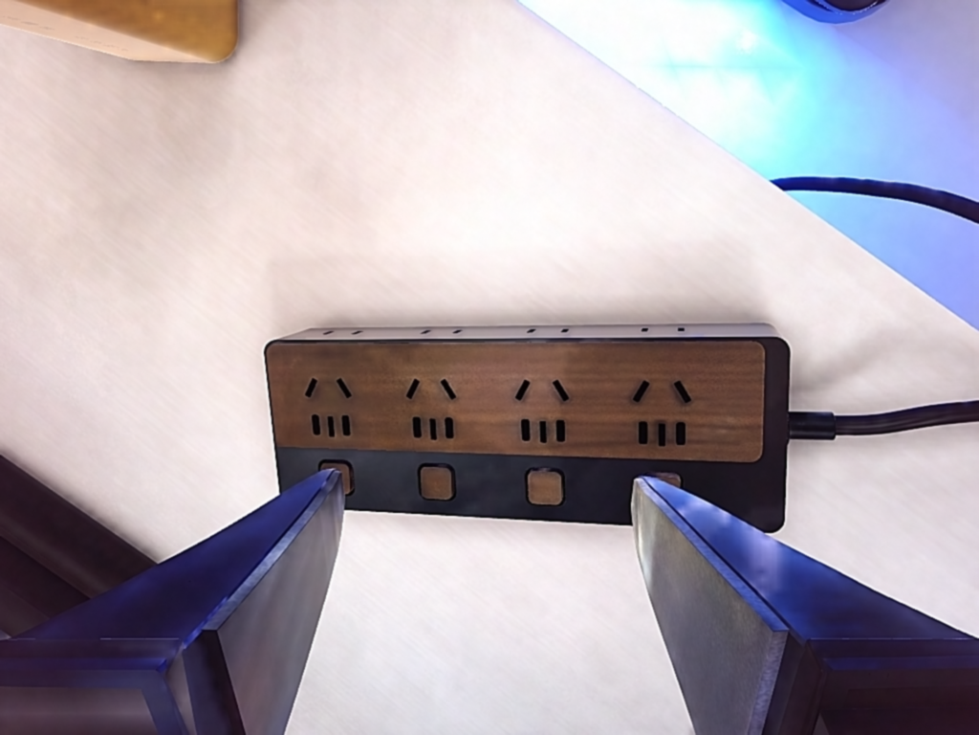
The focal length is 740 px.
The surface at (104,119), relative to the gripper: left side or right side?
Going by the photo, left.
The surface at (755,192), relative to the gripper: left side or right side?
Going by the photo, right.
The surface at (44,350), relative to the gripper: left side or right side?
Going by the photo, left.
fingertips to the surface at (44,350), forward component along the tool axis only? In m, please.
0.179 m or so.
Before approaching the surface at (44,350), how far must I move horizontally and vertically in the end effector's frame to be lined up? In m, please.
The in-plane displacement from the gripper axis to the surface at (44,350) amounts to 0.213 m left and 0.060 m down.
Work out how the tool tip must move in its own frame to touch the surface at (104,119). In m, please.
You'd move 0.167 m left, 0.043 m up and 0.198 m forward.
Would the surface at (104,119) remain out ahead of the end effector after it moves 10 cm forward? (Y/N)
Y
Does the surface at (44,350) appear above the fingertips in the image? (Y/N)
Y.
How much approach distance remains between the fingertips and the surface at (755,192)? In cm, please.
About 12.6 cm.
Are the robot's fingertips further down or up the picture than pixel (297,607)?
The robot's fingertips are further up in the picture.
